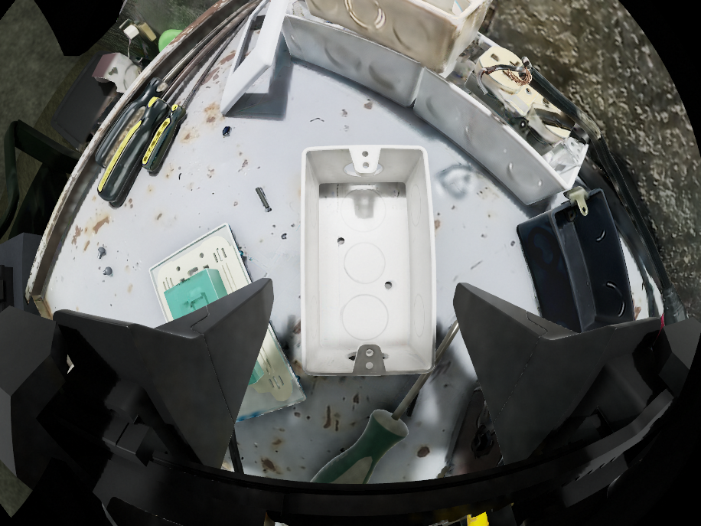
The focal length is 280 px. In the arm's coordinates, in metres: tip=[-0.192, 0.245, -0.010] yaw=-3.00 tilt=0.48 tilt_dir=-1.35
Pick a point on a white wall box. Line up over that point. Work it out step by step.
White wall box: at (351, 279)
Going straight down, the gripper lands at: (362, 289)
Gap right in the picture ≈ -0.006 m
Gap up in the picture ≈ 0.006 m
Picture right, in the arm's axes = (cos(yaw), sin(yaw)) = (cos(-3.00), sin(-3.00)) = (-0.990, -0.141)
Picture up, in the arm's axes = (-sin(yaw), cos(yaw)) = (0.141, -0.990)
Move = gap right × picture right + gap up × picture up = -0.006 × (-0.990, -0.141) + 0.006 × (0.141, -0.990) = (0.007, -0.005) m
Target = tip + move = (-0.192, 0.245) + (0.007, -0.005) = (-0.185, 0.240) m
Distance to move = √(0.007² + (-0.005)²) = 0.009 m
Lined up before moving (within 0.02 m)? 0.009 < 0.02, so yes
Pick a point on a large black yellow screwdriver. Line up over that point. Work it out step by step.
Large black yellow screwdriver: at (130, 149)
Going straight down, the gripper lands at: (362, 289)
Gap right in the picture ≈ -0.173 m
Gap up in the picture ≈ 0.097 m
Picture right, in the arm's axes = (cos(yaw), sin(yaw)) = (cos(-3.00), sin(-3.00)) = (-0.990, -0.141)
Picture up, in the arm's axes = (-sin(yaw), cos(yaw)) = (0.141, -0.990)
Move = gap right × picture right + gap up × picture up = -0.173 × (-0.990, -0.141) + 0.097 × (0.141, -0.990) = (0.185, -0.072) m
Target = tip + move = (-0.192, 0.245) + (0.185, -0.072) = (-0.007, 0.173) m
Distance to move = √(0.185² + (-0.072)²) = 0.199 m
Lined up before moving (within 0.02 m)? 0.199 ≥ 0.02, so no
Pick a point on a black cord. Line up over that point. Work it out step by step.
Black cord: at (575, 115)
Going straight down, the gripper lands at: (362, 289)
Gap right in the picture ≈ 0.117 m
Gap up in the picture ≈ 0.094 m
Picture right, in the arm's axes = (cos(yaw), sin(yaw)) = (cos(-3.00), sin(-3.00)) = (-0.990, -0.141)
Picture up, in the arm's axes = (-sin(yaw), cos(yaw)) = (0.141, -0.990)
Move = gap right × picture right + gap up × picture up = 0.117 × (-0.990, -0.141) + 0.094 × (0.141, -0.990) = (-0.103, -0.110) m
Target = tip + move = (-0.192, 0.245) + (-0.103, -0.110) = (-0.295, 0.135) m
Distance to move = √((-0.103)² + (-0.110)²) = 0.151 m
Lined up before moving (within 0.02 m)? 0.151 ≥ 0.02, so no
